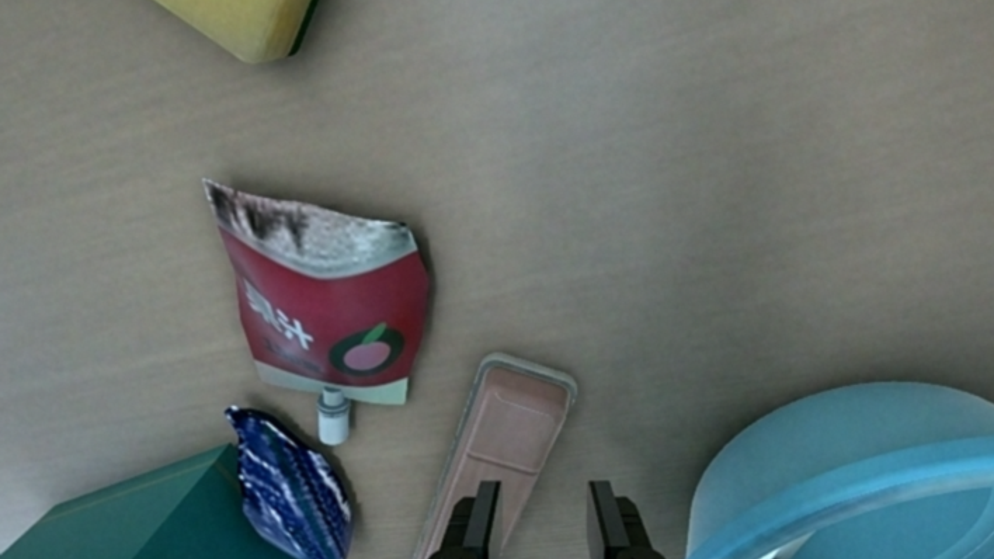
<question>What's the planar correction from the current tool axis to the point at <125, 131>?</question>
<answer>left: 17.5 centimetres; up: 12.9 centimetres</answer>
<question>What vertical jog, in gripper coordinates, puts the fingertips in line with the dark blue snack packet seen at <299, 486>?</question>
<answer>down: 4.9 centimetres</answer>
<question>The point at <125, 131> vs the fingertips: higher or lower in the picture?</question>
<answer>higher</answer>
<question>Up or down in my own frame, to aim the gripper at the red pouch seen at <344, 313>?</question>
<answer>up</answer>
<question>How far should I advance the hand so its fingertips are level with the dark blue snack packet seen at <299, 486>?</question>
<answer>approximately 10.9 centimetres</answer>
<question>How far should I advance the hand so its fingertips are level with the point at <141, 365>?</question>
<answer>approximately 11.8 centimetres</answer>
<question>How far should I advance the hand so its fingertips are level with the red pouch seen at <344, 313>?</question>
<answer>approximately 6.7 centimetres</answer>
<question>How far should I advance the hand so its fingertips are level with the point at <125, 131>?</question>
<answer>approximately 7.6 centimetres</answer>
